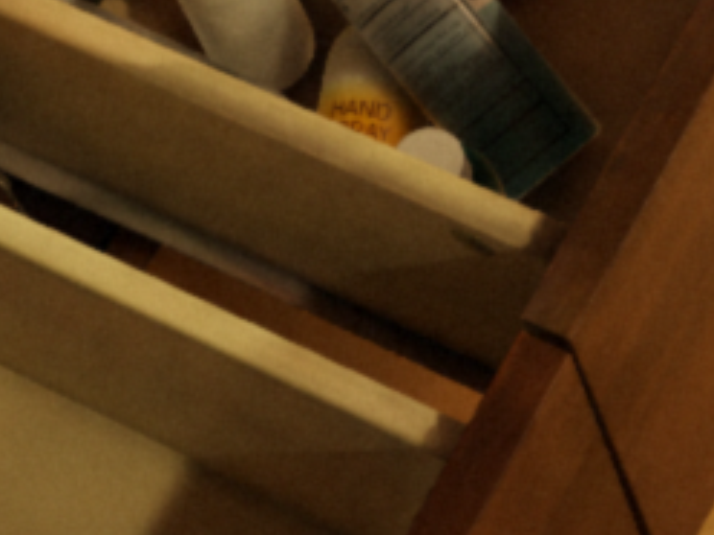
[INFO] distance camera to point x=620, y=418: 1133 millimetres.
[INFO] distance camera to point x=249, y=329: 1104 millimetres.
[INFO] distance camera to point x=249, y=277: 1262 millimetres.
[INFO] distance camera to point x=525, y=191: 1238 millimetres.
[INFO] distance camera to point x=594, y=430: 1111 millimetres.
